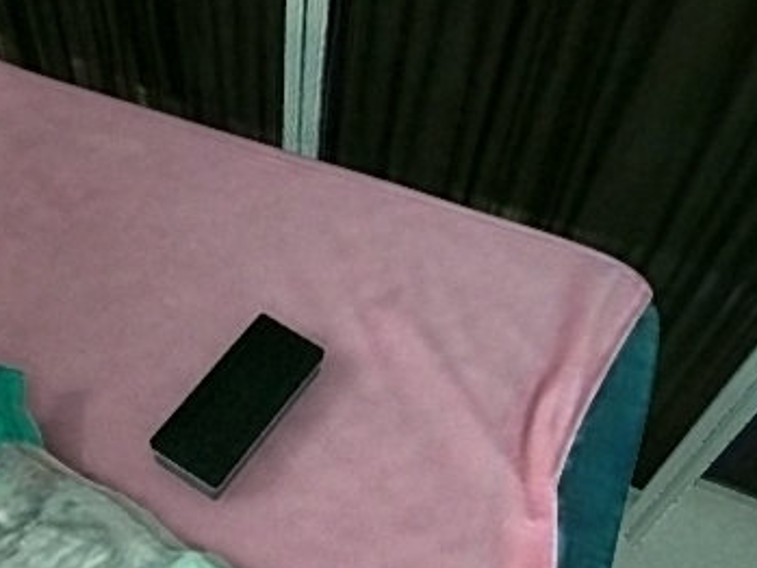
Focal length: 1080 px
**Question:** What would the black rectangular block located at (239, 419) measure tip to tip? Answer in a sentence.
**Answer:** The longest side of the black rectangular block located at (239, 419) is approximately 11.4 cm.

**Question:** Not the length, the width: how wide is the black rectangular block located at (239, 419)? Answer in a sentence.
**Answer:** The physical width of the black rectangular block located at (239, 419) comes out to 5.4 cm.

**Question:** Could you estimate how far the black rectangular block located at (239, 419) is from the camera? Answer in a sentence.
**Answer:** Looking through the camera, the black rectangular block located at (239, 419) is about 64.7 cm away.

